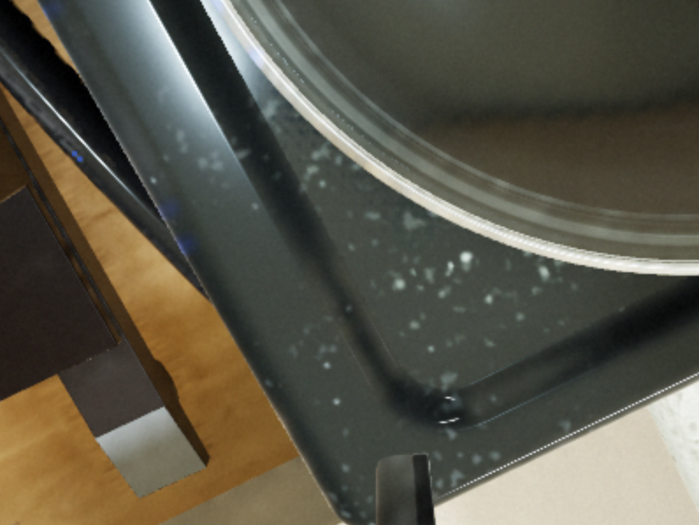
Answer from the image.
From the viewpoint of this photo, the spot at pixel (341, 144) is 9.3 inches away.
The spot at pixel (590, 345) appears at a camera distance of 13.8 inches.
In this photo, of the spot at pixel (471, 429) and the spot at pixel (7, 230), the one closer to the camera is the spot at pixel (471, 429).
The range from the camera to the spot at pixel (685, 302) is 13.7 inches.
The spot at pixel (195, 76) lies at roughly 13.2 inches from the camera.
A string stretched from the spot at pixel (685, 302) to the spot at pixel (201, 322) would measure 38.9 inches.
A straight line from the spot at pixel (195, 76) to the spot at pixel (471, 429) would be 4.5 inches long.
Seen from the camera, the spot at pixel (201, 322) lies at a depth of 51.4 inches.
